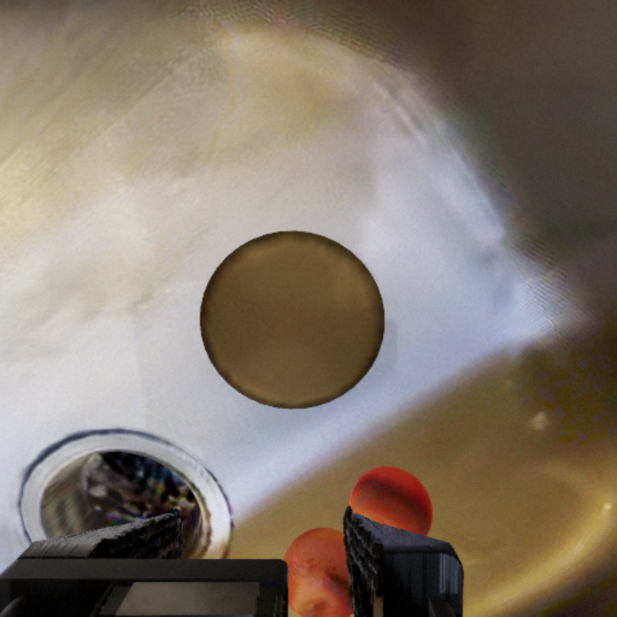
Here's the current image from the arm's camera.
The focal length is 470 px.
lateral and vertical TCP move to point (145, 186) - left 5.0 cm, up 14.1 cm
the brown disc forward distance from tips along the gripper's axis - 1.2 cm
point (145, 186) depth estimate - 19.7 cm
Wrist camera up/down from the gripper axis toward point (100, 430) - up
